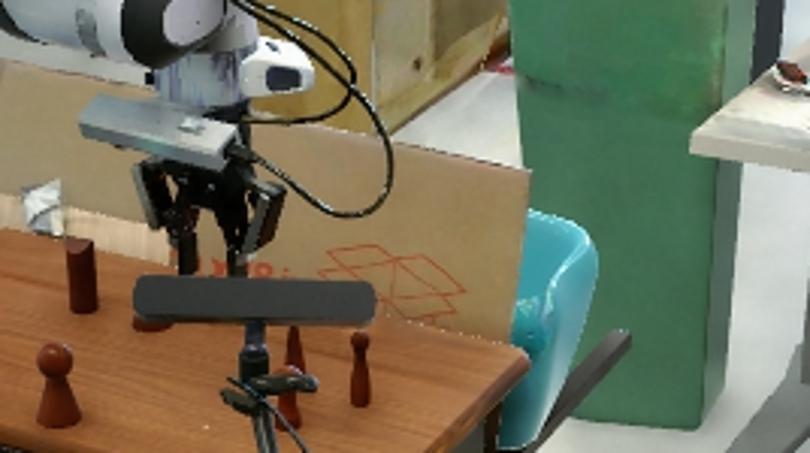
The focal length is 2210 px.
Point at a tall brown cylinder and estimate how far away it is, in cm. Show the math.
Pixel: (80, 249)
Opposite edges: (79, 239), (85, 313)
Size in pixels = √((85 − 79)² + (313 − 239)²) = 74 px
Physical size ≈ 7.4 cm
Distance = focal length × physical size ÷ size in pixels = 2210 × 7.4 ÷ 74 = 221.0 cm
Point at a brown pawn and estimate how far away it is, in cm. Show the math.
Pixel: (55, 369)
Opposite edges: (58, 342), (58, 428)
Size in pixels = 428 − 342 = 86 px
Physical size ≈ 7.7 cm
Distance = focal length × physical size ÷ size in pixels = 2210 × 7.7 ÷ 86 = 197.9 cm
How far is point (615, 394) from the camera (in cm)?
346.0
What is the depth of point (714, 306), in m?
3.418
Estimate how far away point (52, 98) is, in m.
2.240
